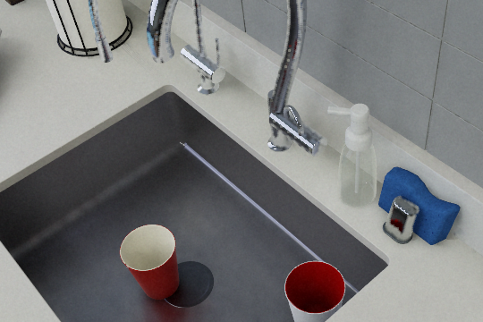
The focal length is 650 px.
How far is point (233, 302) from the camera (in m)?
1.092
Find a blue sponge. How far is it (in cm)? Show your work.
Position in the image: (397, 179)
Edge pixels: (383, 181), (450, 229)
Size in pixels = √((450 - 383)² + (229 - 181)²) = 82 px
Actual size ≈ 11.8 cm
Depth = focal length × actual size / size in pixels = 650 × 11.8 / 82 = 93.5 cm
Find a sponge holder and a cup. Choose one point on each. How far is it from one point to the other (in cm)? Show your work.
Sponge holder: pixel (408, 216), depth ≈ 92.3 cm
Cup: pixel (148, 251), depth ≈ 110.8 cm
Difference across the image ≈ 41.1 cm
Depth difference = 110.8 - 92.3 = 18.5 cm
Straight-line distance = √(difference across the image² + depth difference²) = √(41.1² + 18.5²) = 45.1 cm
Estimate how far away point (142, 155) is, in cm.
128.7
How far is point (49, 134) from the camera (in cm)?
115.4
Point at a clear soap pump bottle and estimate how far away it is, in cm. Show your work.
Position in the image: (356, 190)
Edge pixels: (339, 157), (374, 153)
Size in pixels = √((374 - 339)² + (157 - 153)²) = 35 px
Actual size ≈ 5.1 cm
Depth = focal length × actual size / size in pixels = 650 × 5.1 / 35 = 94.7 cm
